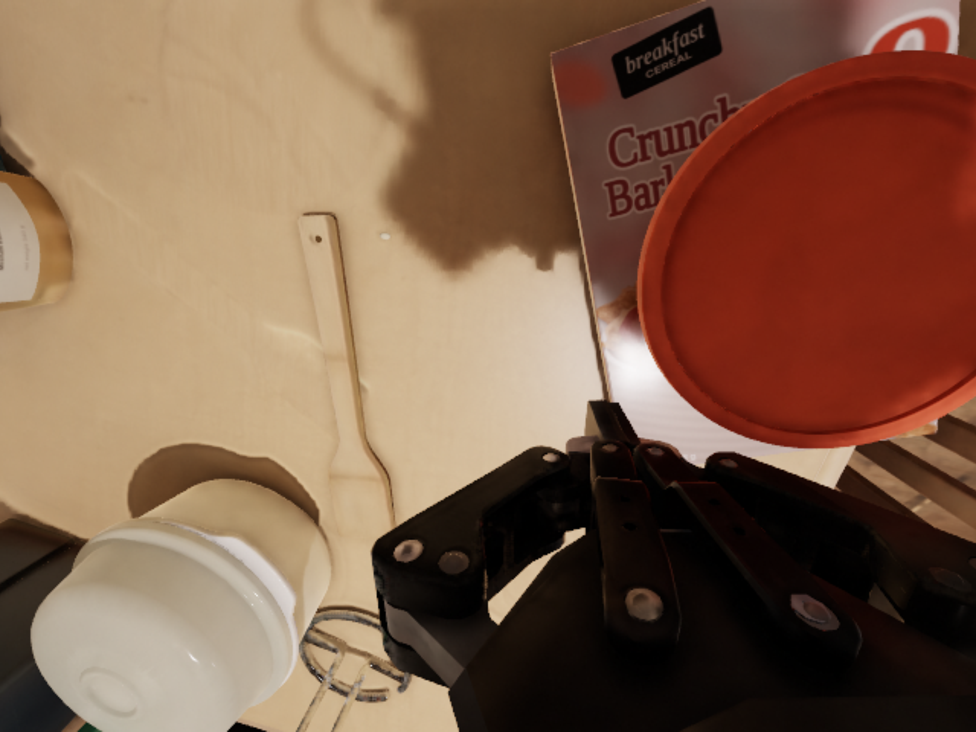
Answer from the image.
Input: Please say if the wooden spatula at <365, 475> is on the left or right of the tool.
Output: Easy: left.
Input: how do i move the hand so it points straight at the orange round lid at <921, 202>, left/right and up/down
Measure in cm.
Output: Move 12.1cm right and 8.3cm up to align with the orange round lid at <921, 202>.
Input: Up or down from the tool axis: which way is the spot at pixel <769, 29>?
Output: For pointing at the spot at pixel <769, 29>, the required vertical shift in the tool frame is up.
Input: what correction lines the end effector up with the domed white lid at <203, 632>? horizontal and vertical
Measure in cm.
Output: The offset is 25.7cm left and 20.3cm down.
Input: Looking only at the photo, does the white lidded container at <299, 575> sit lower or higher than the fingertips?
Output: In the photo, the white lidded container at <299, 575> appears lower than the fingertips.
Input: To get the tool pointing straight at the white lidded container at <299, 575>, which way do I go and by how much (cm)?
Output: The offset is 22.6cm left and 22.4cm down.
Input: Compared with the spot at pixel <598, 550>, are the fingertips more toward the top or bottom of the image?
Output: The fingertips are nearer the top of the image than the spot at pixel <598, 550>.
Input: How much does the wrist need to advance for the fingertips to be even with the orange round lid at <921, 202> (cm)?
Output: Something like 2.8cm.
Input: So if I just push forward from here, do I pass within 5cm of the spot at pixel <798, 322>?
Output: no
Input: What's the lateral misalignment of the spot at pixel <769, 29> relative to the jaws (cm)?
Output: 9.0cm right.
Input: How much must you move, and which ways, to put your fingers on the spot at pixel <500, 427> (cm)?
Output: The spot at pixel <500, 427> is 4.7cm left, 8.9cm down and 17.0cm forward.
